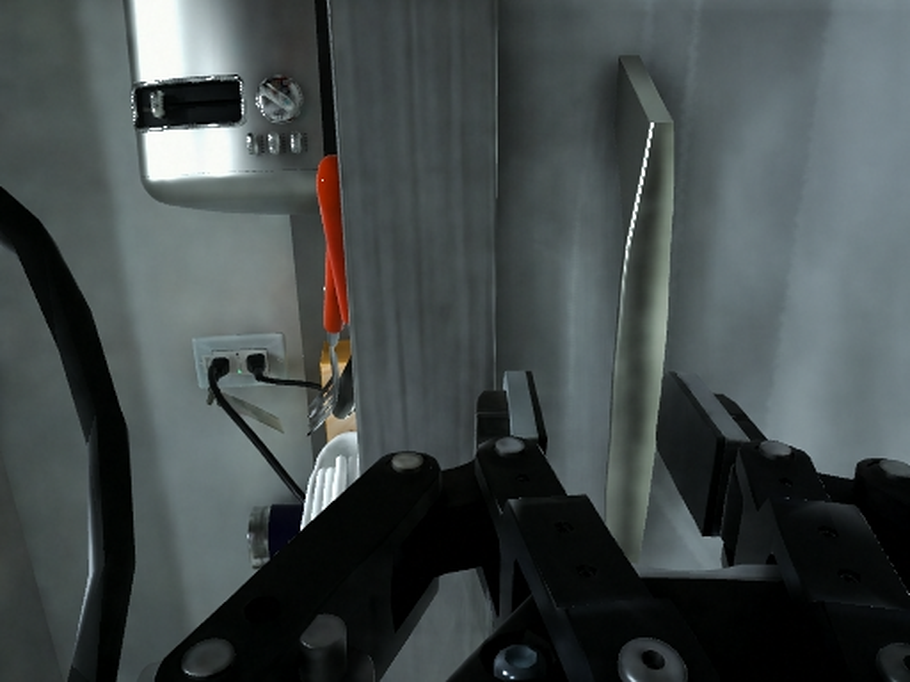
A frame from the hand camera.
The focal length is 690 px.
Could you tell me how far to the left or right the red handled fork @ <333, 324> is from the fingers, in inches? -> I'd say 3.7 in left.
how far away is the red handled fork @ <333, 324> from the camera in this shot
Report lengths in inches. -> 12.9 in, roughly.
distance left right from fingers to point <663, 171>, in inches? -> Estimate: 0.7 in right.
How far above or below the gripper's pointing line is point <544, 0> in the wrist camera image, in inches? -> Should be 3.8 in up.
